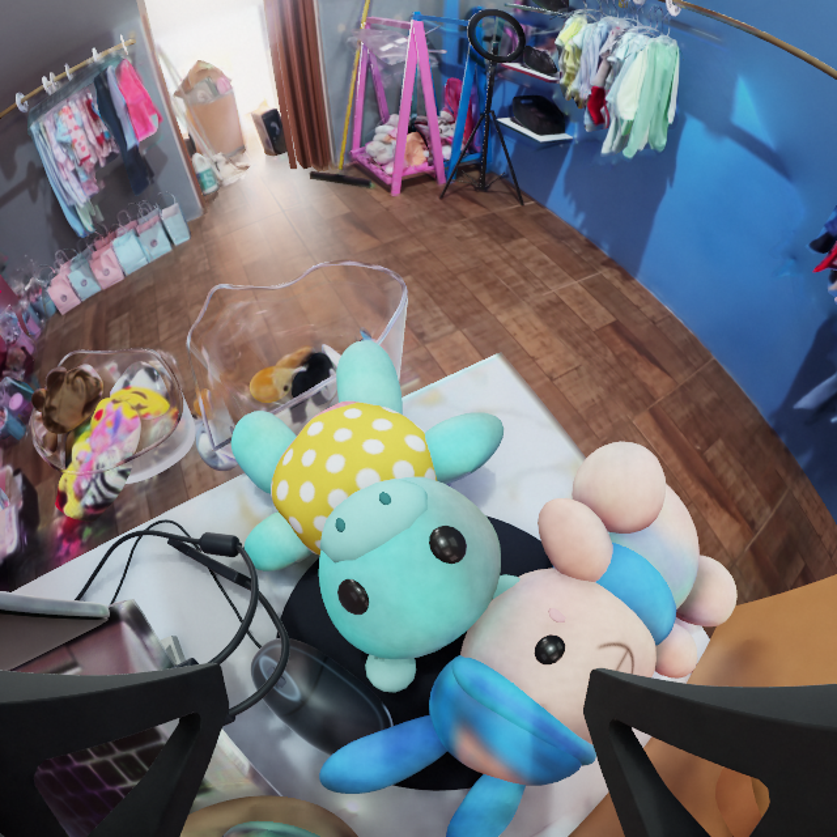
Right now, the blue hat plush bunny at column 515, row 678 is eight centimetres from the gripper tips.
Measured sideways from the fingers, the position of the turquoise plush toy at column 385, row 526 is one centimetre to the left.
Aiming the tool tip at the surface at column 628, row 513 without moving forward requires ten centimetres to the right and three centimetres up.
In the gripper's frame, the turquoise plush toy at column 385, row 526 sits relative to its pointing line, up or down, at three centimetres up.
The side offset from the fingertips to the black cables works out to eleven centimetres to the left.
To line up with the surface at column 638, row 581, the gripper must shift right.
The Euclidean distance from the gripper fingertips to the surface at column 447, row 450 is fifteen centimetres.
